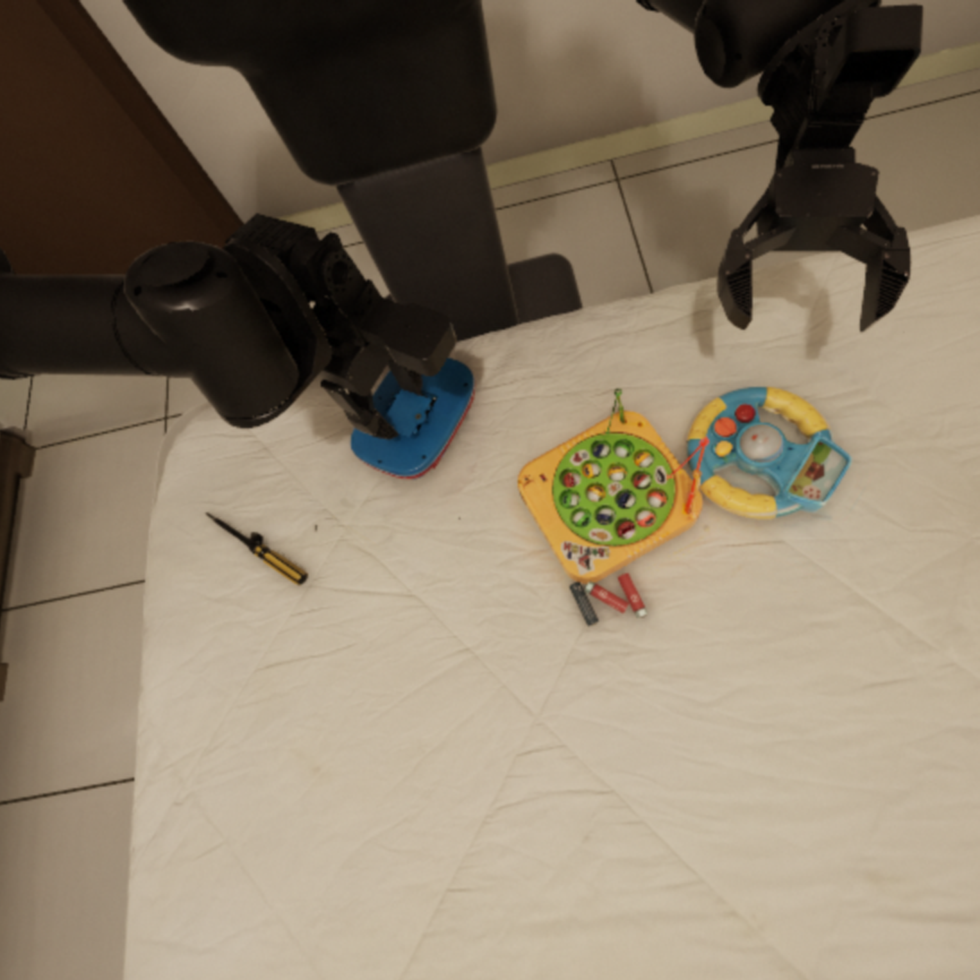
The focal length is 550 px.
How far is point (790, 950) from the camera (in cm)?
49.7
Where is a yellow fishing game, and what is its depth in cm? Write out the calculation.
Location: (583, 550)
Edge pixels: (543, 533), (675, 457)
Span in the image = sqrt((675 - 543)^2 + (533 - 457)^2) = 152 px
Real span ≈ 17.3 cm
Distance from the camera = focal length * real span / span in the image = 550 * 17.3 / 152 = 62.6 cm
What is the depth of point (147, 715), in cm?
65.8
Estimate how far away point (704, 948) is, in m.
0.51
